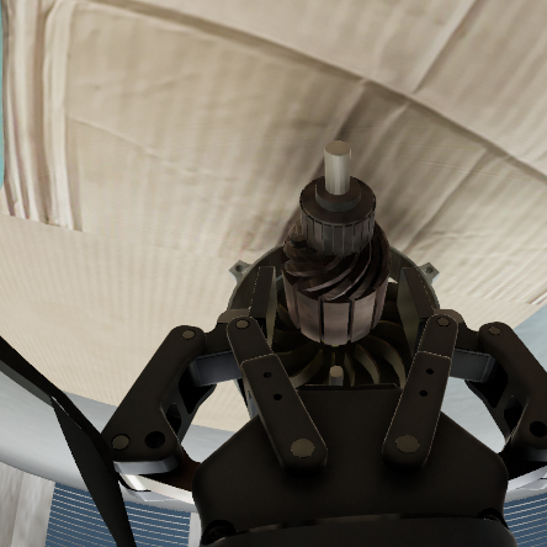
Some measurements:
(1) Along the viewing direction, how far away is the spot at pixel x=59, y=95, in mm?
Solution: 155
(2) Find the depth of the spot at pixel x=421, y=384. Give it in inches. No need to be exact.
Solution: 4
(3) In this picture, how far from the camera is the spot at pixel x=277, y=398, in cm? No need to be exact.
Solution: 11
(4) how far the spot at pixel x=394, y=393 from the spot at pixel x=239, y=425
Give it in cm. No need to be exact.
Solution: 48
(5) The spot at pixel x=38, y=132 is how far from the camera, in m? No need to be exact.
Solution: 0.17
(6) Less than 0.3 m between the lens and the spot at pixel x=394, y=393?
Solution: yes
